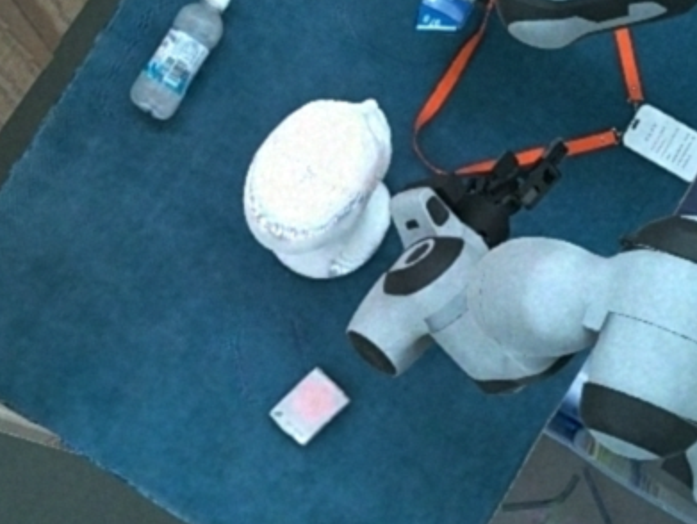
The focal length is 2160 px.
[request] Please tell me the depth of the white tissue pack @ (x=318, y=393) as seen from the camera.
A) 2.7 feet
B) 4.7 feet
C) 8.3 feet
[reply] C
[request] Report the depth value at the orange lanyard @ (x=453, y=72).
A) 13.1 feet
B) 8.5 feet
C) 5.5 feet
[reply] B
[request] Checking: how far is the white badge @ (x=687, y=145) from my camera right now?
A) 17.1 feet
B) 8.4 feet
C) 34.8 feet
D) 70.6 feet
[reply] B
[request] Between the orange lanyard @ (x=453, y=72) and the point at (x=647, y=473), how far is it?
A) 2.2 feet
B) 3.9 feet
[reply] A
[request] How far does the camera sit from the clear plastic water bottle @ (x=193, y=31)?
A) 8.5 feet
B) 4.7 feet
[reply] A
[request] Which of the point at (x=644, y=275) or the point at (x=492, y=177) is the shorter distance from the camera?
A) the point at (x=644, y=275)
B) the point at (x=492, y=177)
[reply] A
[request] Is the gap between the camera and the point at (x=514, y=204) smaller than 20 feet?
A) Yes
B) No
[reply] A
